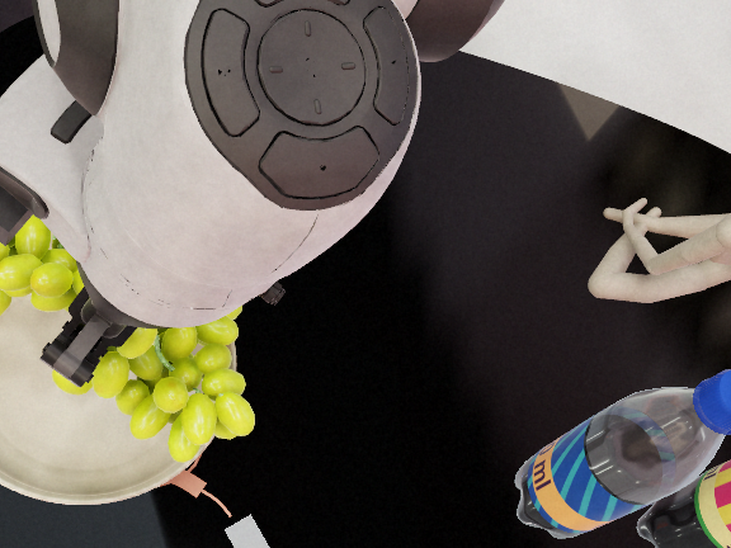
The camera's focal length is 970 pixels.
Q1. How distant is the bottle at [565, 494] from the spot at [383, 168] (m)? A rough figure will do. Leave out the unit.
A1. 0.42

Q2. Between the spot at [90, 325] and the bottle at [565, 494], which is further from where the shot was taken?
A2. bottle at [565, 494]

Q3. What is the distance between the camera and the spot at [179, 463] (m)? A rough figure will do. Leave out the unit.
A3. 0.62

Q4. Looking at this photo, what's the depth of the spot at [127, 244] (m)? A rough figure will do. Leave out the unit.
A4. 0.34

